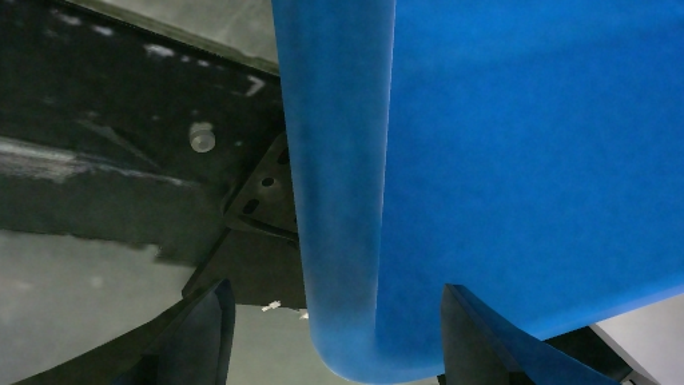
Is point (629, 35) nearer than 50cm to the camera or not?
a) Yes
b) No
a
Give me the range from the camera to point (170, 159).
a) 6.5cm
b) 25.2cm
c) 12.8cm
b
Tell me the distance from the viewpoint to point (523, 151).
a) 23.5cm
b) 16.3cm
a
